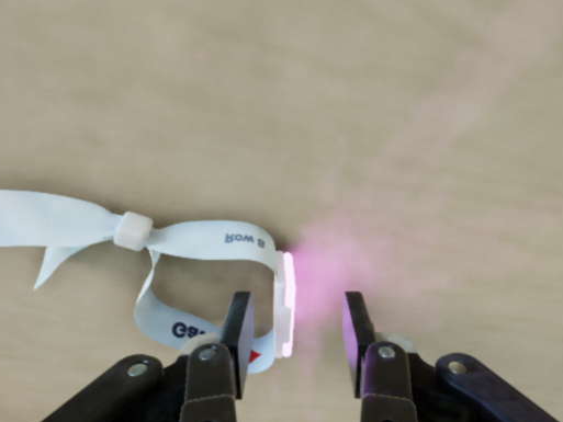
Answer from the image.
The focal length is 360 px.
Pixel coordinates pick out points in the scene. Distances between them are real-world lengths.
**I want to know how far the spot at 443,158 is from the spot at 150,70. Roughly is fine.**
4 in

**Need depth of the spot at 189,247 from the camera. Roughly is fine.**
5 in

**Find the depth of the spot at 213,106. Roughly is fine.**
5 in

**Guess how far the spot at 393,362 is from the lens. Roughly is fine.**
4 in

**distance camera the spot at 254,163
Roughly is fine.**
5 in

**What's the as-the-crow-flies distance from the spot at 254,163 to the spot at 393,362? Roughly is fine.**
3 in

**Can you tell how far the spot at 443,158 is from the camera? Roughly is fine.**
5 in

